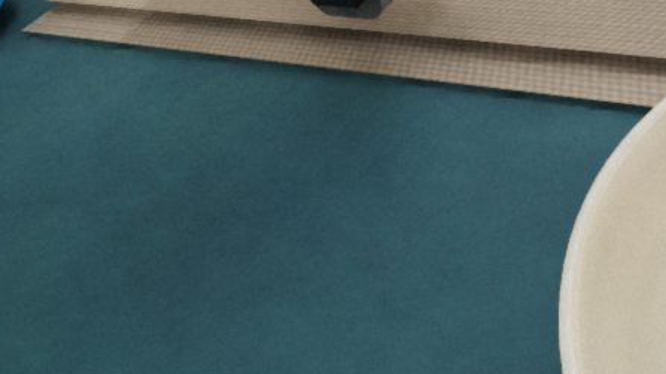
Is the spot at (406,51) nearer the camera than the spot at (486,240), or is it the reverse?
The spot at (486,240).
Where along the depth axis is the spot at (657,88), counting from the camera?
About 217 mm.
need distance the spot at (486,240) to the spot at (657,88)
About 62 mm.
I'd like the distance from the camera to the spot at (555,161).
About 210 mm.
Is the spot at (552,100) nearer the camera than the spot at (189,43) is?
Yes.
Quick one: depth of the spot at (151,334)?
About 201 mm.
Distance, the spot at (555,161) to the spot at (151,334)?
About 99 mm.
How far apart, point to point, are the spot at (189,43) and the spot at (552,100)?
About 125 mm.
